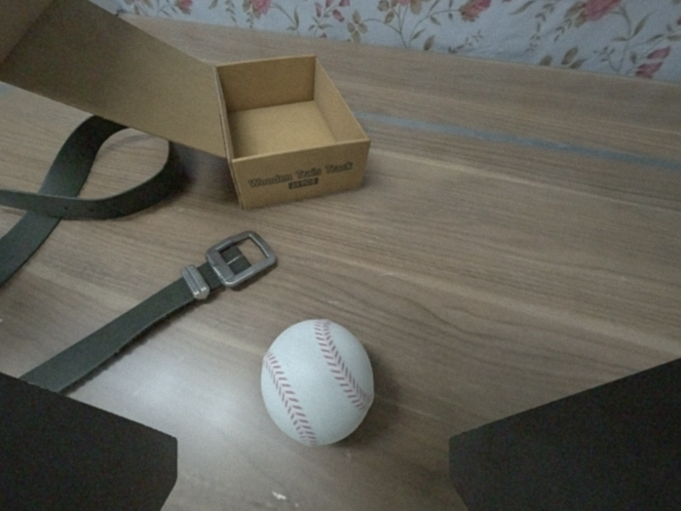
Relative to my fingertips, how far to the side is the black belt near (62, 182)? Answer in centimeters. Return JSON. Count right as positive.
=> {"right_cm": -28.5}
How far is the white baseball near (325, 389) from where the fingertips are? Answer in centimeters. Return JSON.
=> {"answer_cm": 6.6}
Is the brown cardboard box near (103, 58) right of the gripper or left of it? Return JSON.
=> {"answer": "left"}
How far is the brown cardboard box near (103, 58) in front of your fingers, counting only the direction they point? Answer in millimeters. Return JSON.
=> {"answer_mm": 148}
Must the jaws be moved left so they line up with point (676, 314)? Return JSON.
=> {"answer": false}
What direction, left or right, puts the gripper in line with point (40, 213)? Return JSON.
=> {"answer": "left"}
